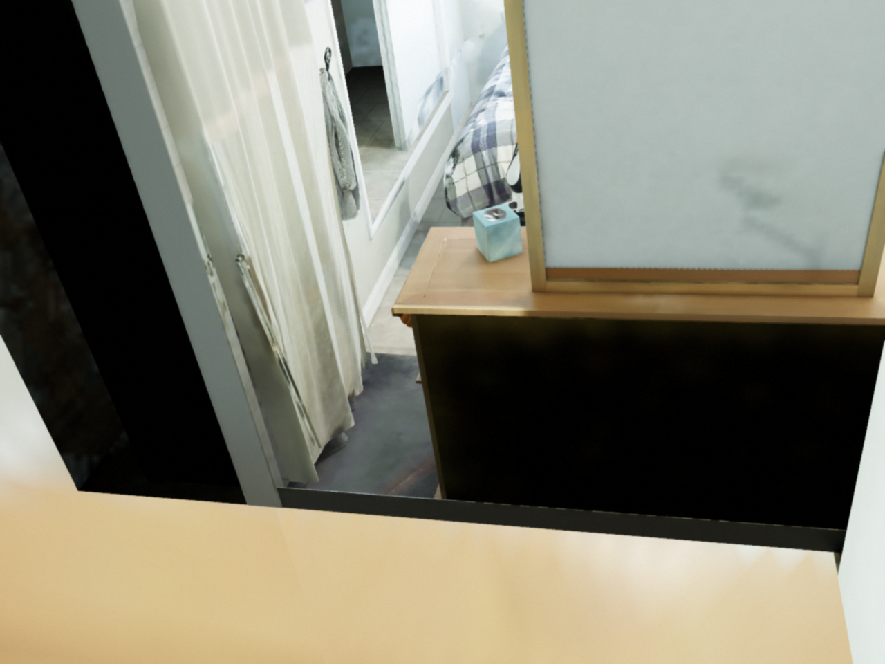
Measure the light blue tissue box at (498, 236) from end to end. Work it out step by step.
Actual span ≈ 16.3 cm
Opposite edges: (491, 207), (504, 257)
Apparent span = √((504 - 491)² + (257 - 207)²) = 52 px
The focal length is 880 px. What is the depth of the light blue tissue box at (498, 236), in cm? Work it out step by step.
Distance from the camera = focal length · actual span / apparent span = 880 · 16.3 / 52 = 275.8 cm
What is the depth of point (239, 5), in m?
2.501
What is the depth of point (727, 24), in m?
1.936
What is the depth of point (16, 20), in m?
2.275
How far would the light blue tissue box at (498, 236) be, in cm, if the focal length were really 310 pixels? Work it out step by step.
Distance from the camera = focal length · actual span / apparent span = 310 · 16.3 / 52 = 97.2 cm
